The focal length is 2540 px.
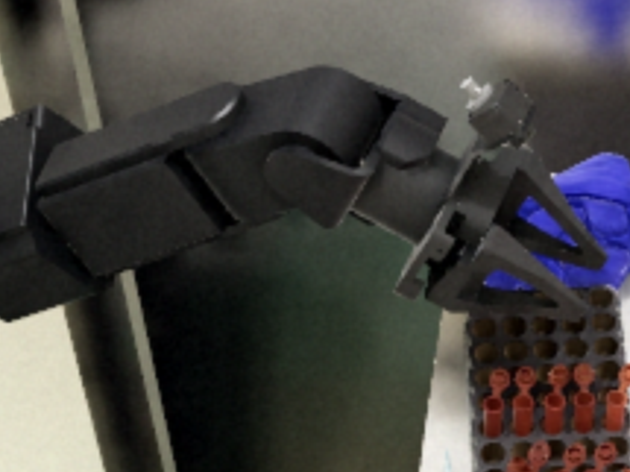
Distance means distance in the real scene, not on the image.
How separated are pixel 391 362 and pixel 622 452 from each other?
454mm

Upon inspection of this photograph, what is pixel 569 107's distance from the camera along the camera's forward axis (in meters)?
1.67

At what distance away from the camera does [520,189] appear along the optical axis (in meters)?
1.47

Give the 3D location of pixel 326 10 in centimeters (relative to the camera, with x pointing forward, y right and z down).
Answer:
(162.2, 0.7, -14.4)

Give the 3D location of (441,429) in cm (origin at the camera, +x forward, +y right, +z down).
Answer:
(151.5, 7.5, 11.5)

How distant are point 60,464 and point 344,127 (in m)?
1.26

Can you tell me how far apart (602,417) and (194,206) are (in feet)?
0.88

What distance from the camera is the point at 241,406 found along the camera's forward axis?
1.99m

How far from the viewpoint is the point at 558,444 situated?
1.48 meters

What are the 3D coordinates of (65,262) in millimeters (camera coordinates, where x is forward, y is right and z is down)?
(1550, -152, 16)

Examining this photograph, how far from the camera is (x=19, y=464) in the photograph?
263.7 cm

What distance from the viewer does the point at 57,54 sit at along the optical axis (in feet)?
5.53

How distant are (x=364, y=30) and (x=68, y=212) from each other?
239mm

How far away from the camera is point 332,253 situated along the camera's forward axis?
5.972 ft

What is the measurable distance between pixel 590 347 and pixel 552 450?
0.07 m

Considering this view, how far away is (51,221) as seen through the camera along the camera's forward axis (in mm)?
1538

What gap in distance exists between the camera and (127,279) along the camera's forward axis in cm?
187.6
